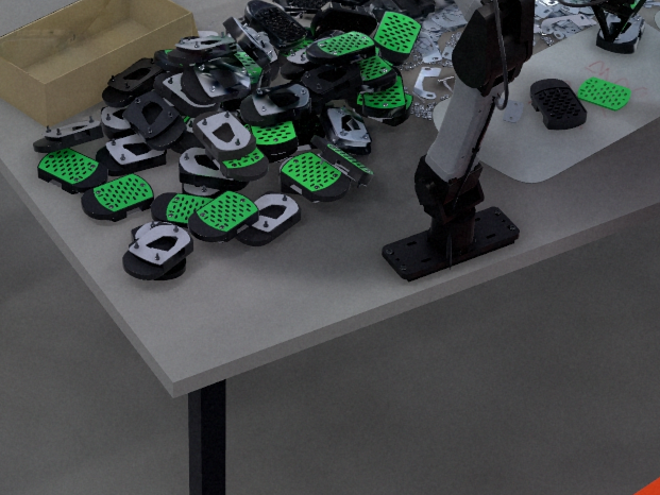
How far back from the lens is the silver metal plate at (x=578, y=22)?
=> approx. 3.72 m
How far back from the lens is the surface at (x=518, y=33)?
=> approx. 3.01 m
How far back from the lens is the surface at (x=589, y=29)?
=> approx. 3.72 m
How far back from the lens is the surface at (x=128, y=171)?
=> approx. 3.40 m
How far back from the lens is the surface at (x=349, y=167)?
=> approx. 3.35 m
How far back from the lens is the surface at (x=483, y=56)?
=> approx. 2.97 m
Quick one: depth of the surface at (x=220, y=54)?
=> approx. 3.44 m
